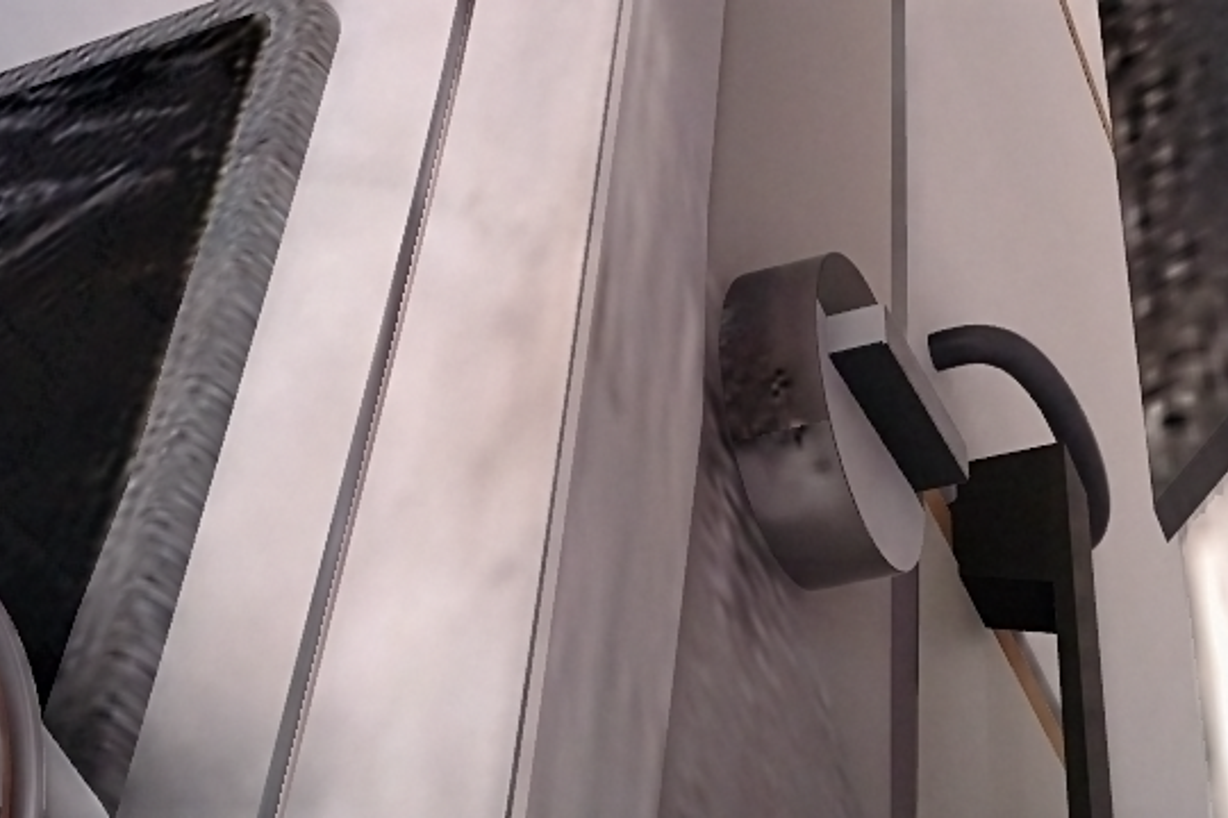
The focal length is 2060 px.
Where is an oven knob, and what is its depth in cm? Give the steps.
Pixel: (865, 432)
Edges: (800, 259), (882, 576)
Size in the image = sqrt((882 - 800)^2 + (576 - 259)^2) = 327 px
Actual size: about 4.1 cm
Depth = focal length * actual size / size in the image = 2060 * 4.1 / 327 = 25.8 cm
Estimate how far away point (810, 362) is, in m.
0.245
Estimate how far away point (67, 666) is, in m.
0.195
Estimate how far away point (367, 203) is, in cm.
23.4
